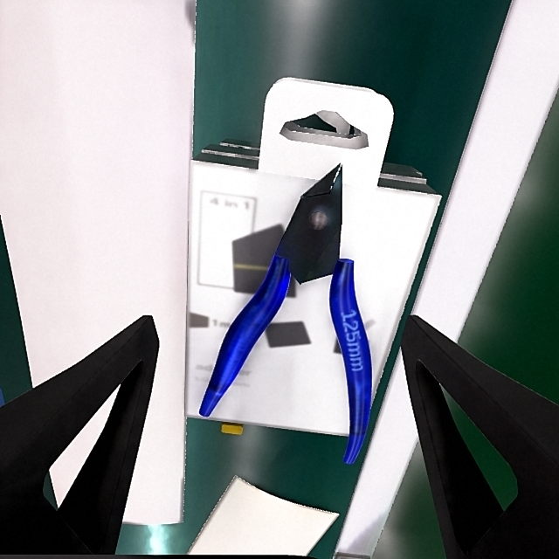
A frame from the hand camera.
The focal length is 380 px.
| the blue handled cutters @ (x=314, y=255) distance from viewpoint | 0.15 m |
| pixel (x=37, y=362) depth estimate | 0.30 m |
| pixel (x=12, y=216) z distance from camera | 0.25 m |
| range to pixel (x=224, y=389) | 0.18 m |
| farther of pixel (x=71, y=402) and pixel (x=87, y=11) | pixel (x=87, y=11) |
